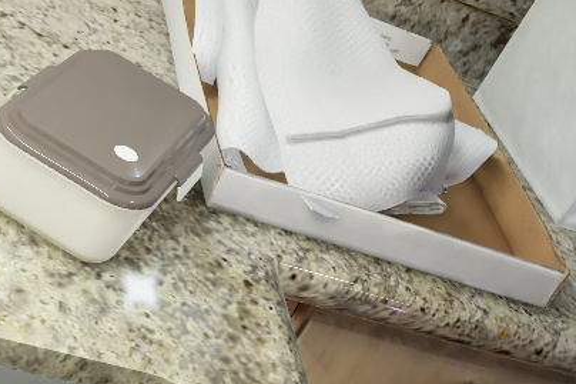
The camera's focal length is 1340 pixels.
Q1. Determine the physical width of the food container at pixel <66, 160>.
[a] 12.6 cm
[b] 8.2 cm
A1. a

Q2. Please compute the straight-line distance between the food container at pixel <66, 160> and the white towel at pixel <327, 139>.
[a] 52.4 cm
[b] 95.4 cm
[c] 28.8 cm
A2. c

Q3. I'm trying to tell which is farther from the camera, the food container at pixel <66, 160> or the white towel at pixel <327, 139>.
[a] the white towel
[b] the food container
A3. a

